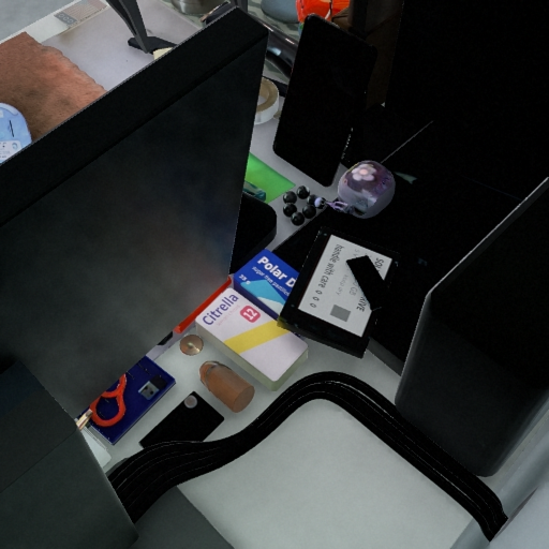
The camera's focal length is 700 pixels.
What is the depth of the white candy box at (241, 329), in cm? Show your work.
Physical size ≈ 8.8 cm
Edges: (210, 305), (294, 371)
Size in pixels = √((294 − 210)² + (371 − 305)²) = 107 px
Distance = focal length × physical size ÷ size in pixels = 700 × 8.8 ÷ 107 = 57.6 cm
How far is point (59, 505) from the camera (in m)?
0.35
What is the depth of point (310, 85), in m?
0.62
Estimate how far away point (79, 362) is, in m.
0.40
